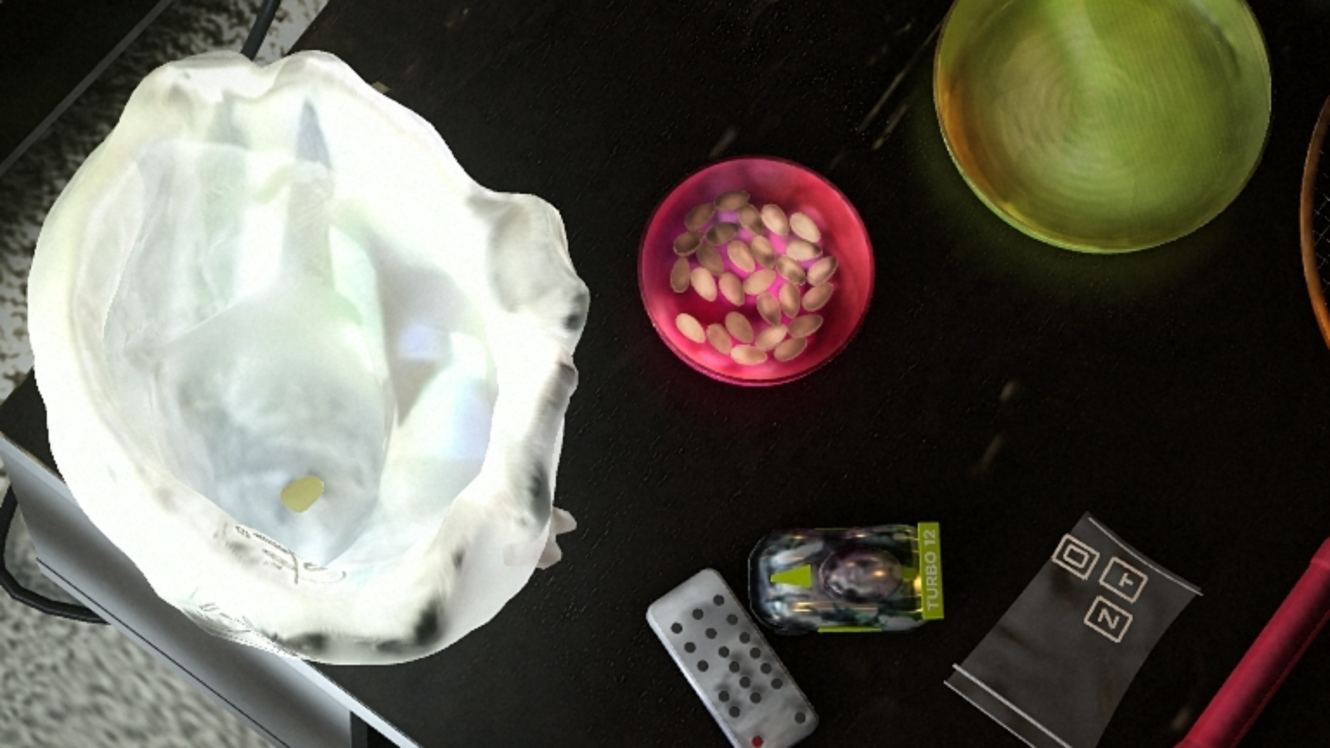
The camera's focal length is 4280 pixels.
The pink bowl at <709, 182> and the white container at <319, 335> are 0.24 meters apart.
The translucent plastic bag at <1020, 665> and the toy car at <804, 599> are 0.12 meters apart.
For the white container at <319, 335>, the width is 0.27 meters.
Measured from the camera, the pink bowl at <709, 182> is 2.22 meters away.
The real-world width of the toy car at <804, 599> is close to 0.05 meters.
